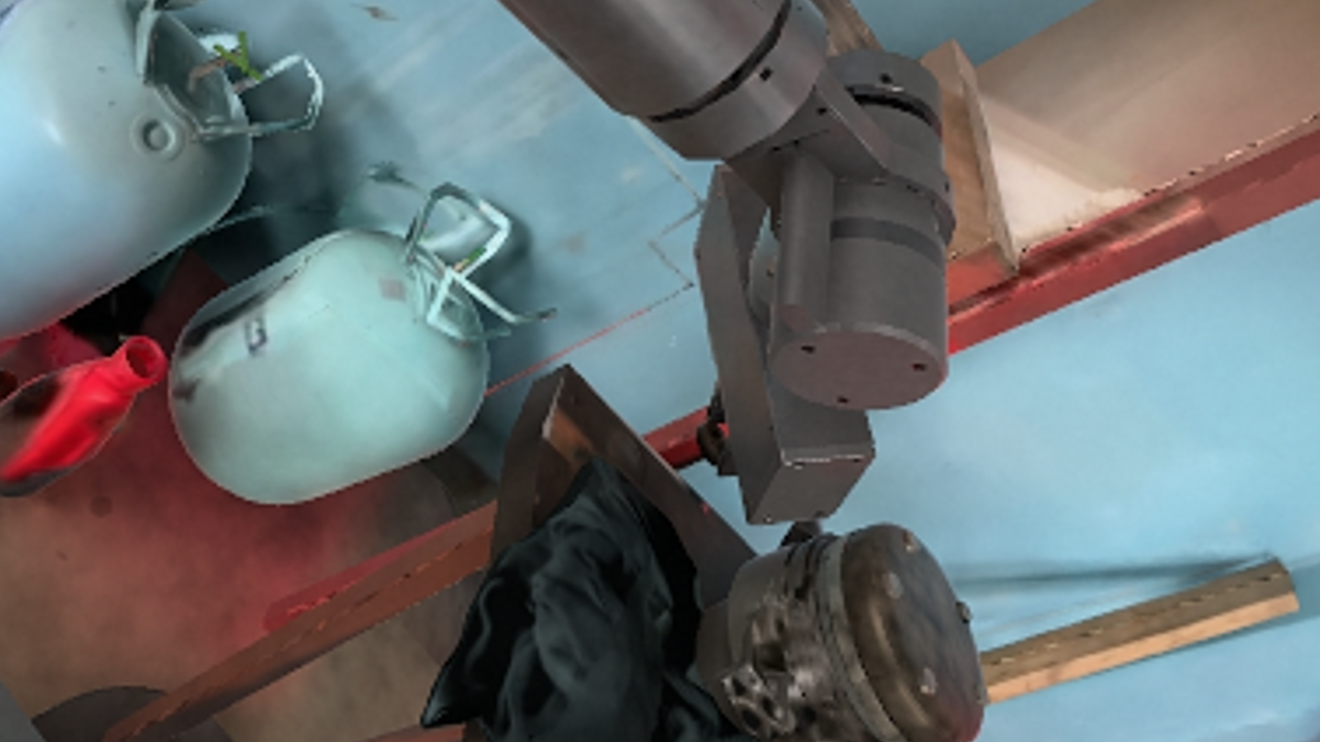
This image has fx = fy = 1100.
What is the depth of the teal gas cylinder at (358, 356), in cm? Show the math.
Physical span ≈ 22.7 cm
Endpoints: (304, 248), (411, 461)
Apparent span = √((411 − 304)² + (461 − 248)²) = 238 px
Distance from the camera = focal length × physical span ÷ apparent span = 1100 × 22.7 ÷ 238 = 104.9 cm
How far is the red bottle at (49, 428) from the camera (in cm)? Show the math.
Physical span ≈ 8.5 cm
Endpoints: (21, 386), (76, 468)
Apparent span = √((76 − 21)² + (468 − 386)²) = 99 px
Distance from the camera = focal length × physical span ÷ apparent span = 1100 × 8.5 ÷ 99 = 94.4 cm
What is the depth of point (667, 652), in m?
0.592
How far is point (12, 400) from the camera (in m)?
0.955
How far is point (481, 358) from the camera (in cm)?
110.1
